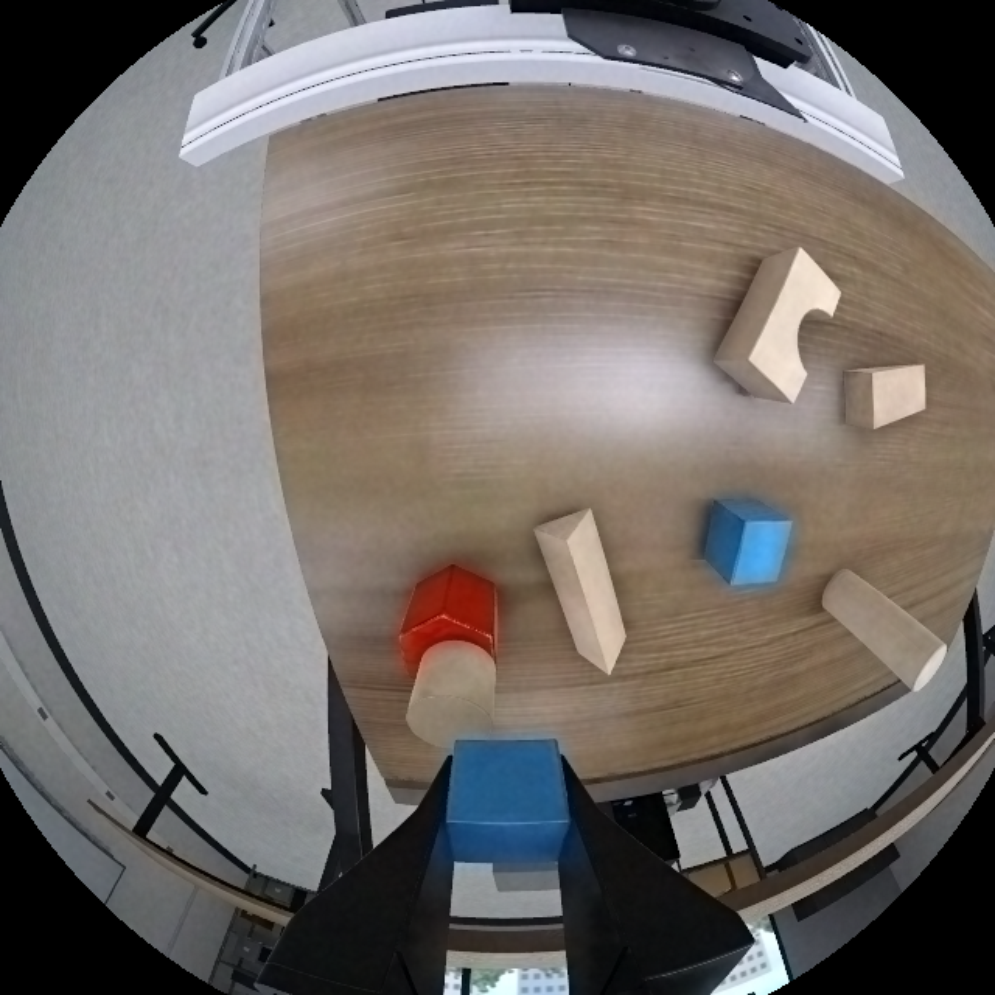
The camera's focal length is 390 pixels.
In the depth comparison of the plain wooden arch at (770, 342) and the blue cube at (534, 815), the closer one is the blue cube.
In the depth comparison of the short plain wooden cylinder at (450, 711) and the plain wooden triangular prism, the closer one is the short plain wooden cylinder.
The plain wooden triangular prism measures 25 mm across.
